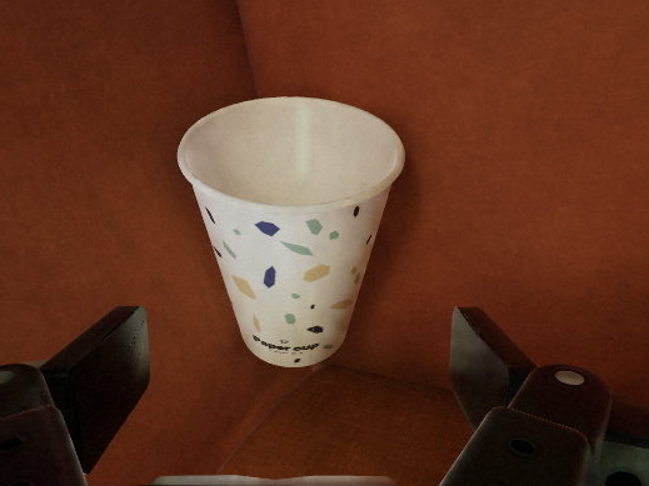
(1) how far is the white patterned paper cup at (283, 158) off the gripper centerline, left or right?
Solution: Just about 13 mm to the left.
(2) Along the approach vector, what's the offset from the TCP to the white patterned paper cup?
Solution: 115 mm in the pointing direction.
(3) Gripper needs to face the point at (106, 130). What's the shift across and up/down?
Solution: I'd say 77 mm to the left and 54 mm up.
